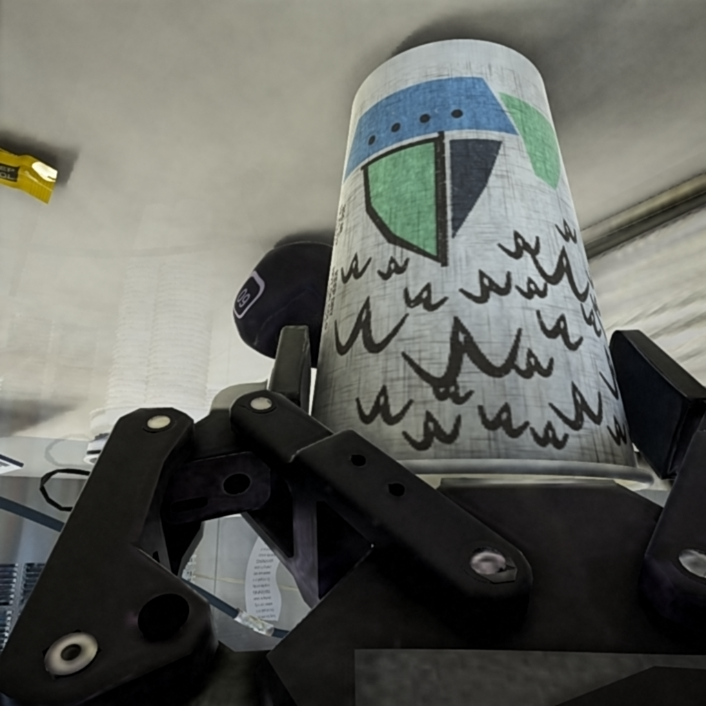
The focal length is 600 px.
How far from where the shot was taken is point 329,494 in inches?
3.57

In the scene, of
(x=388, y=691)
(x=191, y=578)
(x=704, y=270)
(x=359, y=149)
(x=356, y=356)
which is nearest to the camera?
(x=388, y=691)

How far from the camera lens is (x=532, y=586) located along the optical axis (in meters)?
0.080

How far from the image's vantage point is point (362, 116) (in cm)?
16.7

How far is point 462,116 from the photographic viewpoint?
0.148 metres

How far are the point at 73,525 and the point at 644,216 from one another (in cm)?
24.4

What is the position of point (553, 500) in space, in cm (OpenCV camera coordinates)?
(3.2, 2.4, 9.7)

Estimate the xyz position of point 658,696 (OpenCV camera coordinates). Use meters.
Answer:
(0.021, 0.023, 0.041)

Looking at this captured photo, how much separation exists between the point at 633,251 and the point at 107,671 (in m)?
0.262

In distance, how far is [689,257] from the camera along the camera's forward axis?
0.241m

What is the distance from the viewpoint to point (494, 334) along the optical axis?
0.125m

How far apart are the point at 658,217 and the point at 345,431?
20.7 cm

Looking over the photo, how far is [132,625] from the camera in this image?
0.235 feet

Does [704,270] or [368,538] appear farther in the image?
[704,270]

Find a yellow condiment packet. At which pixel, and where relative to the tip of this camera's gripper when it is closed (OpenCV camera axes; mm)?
(41, 176), offset (-144, -62, 50)

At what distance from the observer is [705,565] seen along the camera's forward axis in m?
0.074

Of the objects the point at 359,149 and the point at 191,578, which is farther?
the point at 191,578

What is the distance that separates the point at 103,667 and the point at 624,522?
2.94 inches
